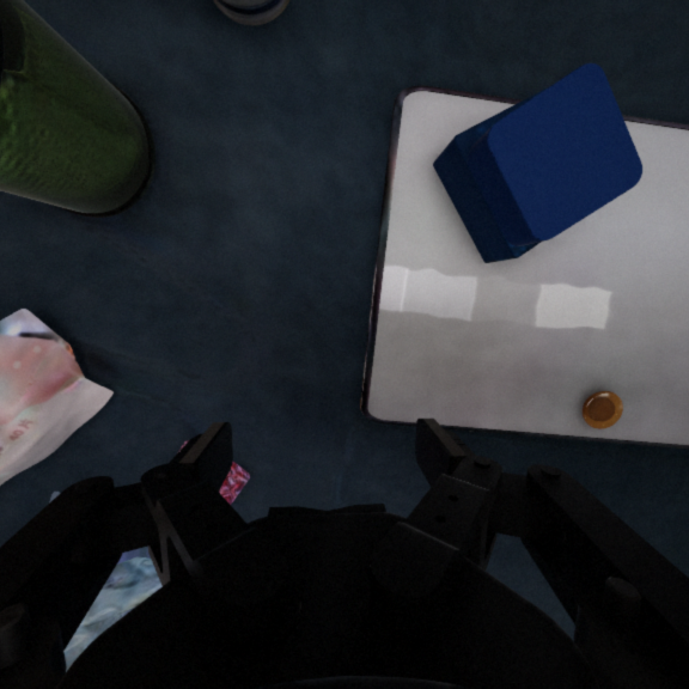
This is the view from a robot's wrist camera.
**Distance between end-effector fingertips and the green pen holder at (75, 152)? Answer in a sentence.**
Measured at the fingertips, my distance to the green pen holder at (75, 152) is 18.4 cm.

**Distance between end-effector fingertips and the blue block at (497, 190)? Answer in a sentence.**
Measured at the fingertips, my distance to the blue block at (497, 190) is 15.3 cm.

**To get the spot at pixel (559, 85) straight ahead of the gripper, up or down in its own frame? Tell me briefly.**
It's up in the gripper's frame.

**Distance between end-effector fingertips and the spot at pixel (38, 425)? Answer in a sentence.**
Measured at the fingertips, my distance to the spot at pixel (38, 425) is 19.7 cm.

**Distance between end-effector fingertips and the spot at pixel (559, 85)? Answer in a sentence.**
Measured at the fingertips, my distance to the spot at pixel (559, 85) is 19.8 cm.

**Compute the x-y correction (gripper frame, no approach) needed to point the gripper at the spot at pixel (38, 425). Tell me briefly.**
Shift 18.7 cm left and 1.8 cm down.

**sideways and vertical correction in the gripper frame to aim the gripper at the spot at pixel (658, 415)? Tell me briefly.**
The gripper should go 26.0 cm right and 2.6 cm down.

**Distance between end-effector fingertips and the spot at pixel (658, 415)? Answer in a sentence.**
Measured at the fingertips, my distance to the spot at pixel (658, 415) is 27.2 cm.

